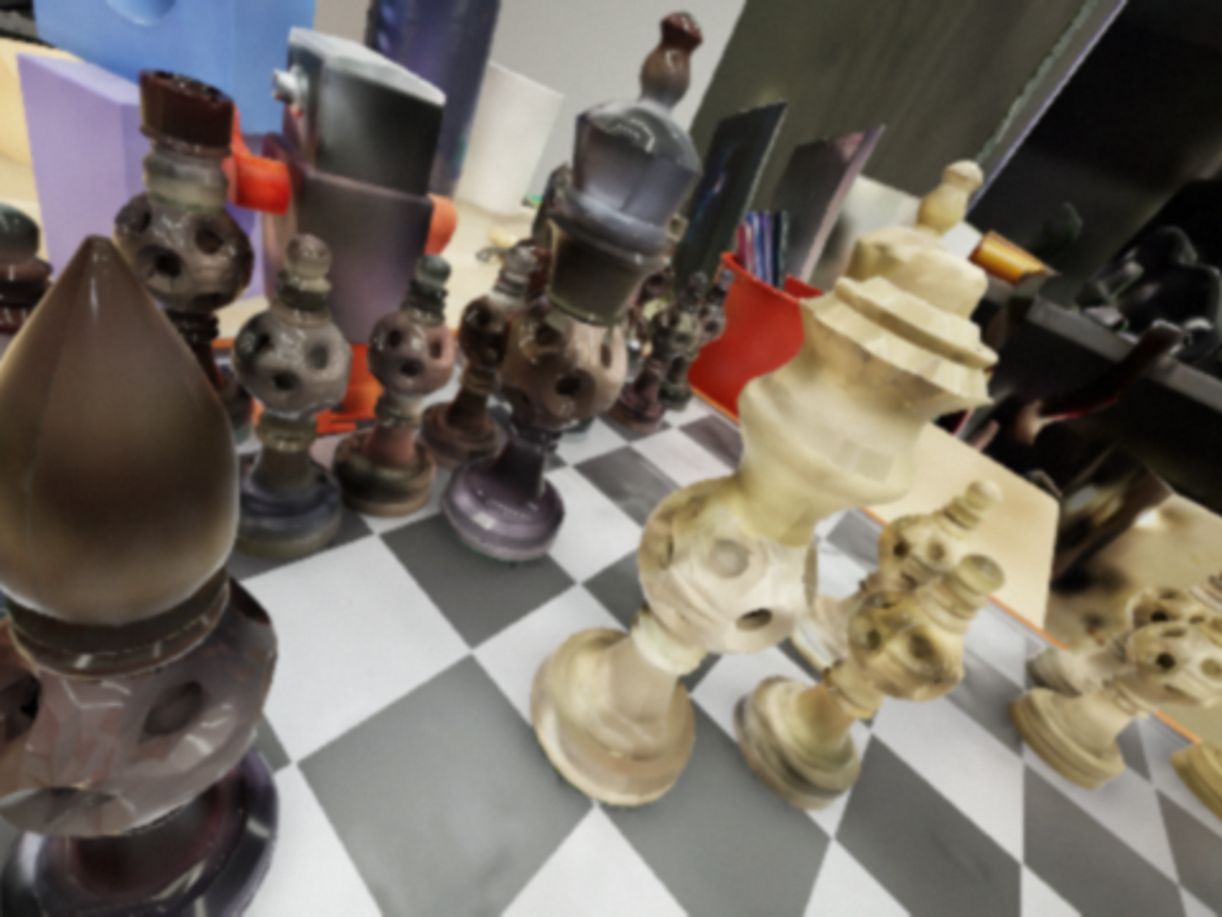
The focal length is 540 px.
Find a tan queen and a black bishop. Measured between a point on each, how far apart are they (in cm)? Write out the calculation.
Tan queen: pixel (754, 597), depth ≈ 7.8 cm
Black bishop: pixel (113, 589), depth ≈ 3.6 cm
Offset across the image ≈ 5.9 cm
Depth offset = 7.8 - 3.6 = 4.2 cm
Distance = sqrt(offset across the image^2 + depth offset^2) = sqrt(5.9^2 + 4.2^2) = 7.2 cm
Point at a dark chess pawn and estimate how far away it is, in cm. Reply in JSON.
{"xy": [283, 375], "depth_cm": 10.3}
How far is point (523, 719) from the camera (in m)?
0.113
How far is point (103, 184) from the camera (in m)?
0.174
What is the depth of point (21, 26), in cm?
42.8
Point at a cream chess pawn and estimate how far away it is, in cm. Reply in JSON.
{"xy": [1085, 742], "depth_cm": 15.8}
